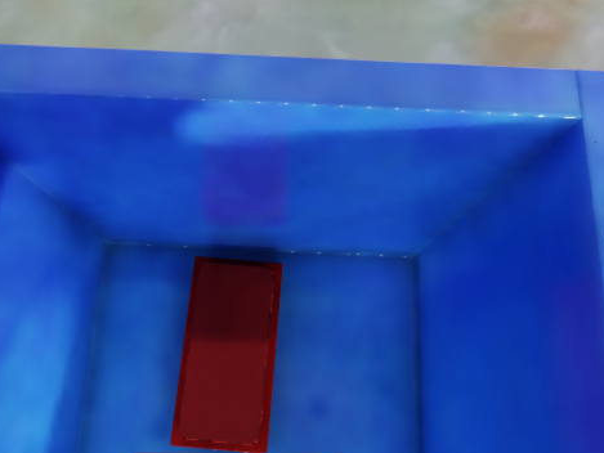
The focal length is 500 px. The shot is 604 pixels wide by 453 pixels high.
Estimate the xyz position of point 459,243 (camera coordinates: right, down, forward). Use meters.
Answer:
(0.048, 0.006, 0.160)

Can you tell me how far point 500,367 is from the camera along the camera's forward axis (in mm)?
128

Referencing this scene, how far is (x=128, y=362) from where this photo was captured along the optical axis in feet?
0.612

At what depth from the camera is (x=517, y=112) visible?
100 millimetres

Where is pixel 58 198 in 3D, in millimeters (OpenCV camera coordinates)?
(-76, -8, 153)

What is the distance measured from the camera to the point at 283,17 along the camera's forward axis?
238 millimetres

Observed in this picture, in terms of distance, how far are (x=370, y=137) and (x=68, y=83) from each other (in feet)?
0.203

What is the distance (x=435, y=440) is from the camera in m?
0.170

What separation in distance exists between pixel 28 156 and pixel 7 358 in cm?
5.4

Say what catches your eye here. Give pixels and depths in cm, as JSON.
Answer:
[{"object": "long red toy brick", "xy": [238, 305], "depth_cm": 17.1}]

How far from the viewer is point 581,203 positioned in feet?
0.324

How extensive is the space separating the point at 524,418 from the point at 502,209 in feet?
0.165

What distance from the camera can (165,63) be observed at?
99 millimetres

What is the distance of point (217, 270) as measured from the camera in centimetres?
17.4
